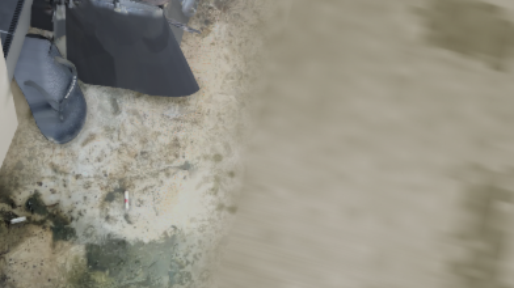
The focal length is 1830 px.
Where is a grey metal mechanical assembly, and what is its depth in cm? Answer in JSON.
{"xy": [110, 17], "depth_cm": 431.7}
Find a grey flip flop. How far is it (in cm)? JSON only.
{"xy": [45, 88], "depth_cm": 449.5}
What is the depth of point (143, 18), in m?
4.310
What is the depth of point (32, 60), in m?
4.519
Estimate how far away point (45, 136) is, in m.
4.451
